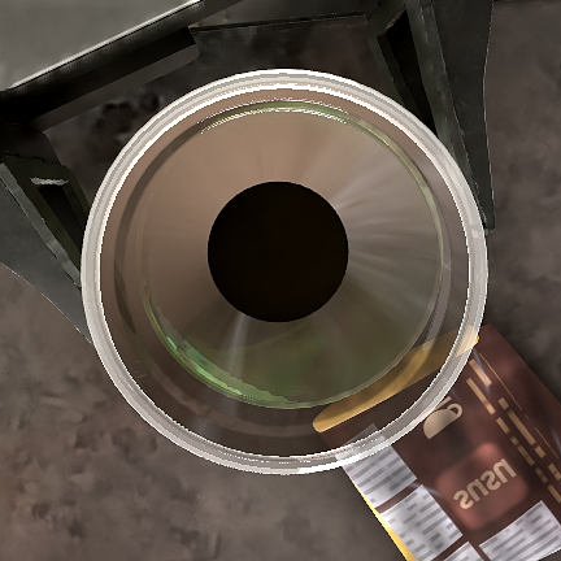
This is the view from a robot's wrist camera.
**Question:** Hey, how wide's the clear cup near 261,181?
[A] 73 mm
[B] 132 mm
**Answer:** [A] 73 mm

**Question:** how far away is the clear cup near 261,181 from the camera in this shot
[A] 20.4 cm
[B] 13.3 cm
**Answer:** [A] 20.4 cm

